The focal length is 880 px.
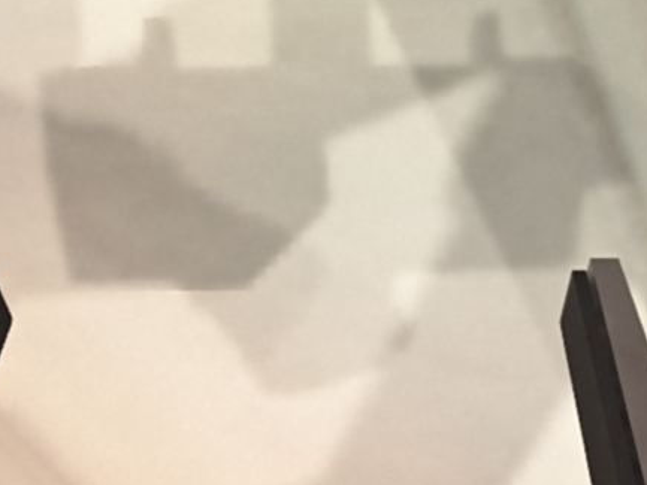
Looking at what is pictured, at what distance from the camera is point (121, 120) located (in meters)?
0.269

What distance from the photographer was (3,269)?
29.7cm

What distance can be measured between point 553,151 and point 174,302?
5.41 inches

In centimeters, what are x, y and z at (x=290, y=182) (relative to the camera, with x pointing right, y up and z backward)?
(-1.0, 1.9, -28.2)

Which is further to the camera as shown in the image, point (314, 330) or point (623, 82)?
point (314, 330)

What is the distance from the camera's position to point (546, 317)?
1.029 feet

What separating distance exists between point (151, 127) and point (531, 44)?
0.118 metres

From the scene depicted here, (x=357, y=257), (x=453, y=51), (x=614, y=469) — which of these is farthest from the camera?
(x=357, y=257)

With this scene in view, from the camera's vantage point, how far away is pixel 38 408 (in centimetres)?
32.9

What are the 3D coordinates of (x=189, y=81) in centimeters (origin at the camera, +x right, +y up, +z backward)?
(-4.0, 4.8, -26.3)

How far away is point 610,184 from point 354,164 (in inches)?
3.34

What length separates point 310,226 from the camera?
29.1 cm

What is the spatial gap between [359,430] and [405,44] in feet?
0.507

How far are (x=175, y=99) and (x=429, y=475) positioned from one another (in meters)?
0.184

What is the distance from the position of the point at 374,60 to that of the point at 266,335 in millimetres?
108

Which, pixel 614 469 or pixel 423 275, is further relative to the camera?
pixel 423 275

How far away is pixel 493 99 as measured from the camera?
26.9 cm

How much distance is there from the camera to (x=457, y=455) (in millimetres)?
348

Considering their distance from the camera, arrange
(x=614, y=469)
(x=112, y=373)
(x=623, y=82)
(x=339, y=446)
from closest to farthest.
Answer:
(x=614, y=469) < (x=623, y=82) < (x=112, y=373) < (x=339, y=446)

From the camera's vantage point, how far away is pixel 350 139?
27.5 centimetres

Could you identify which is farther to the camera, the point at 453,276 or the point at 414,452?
the point at 414,452

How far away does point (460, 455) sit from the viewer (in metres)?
0.348

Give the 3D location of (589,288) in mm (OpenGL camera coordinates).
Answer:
(37, -6, -121)
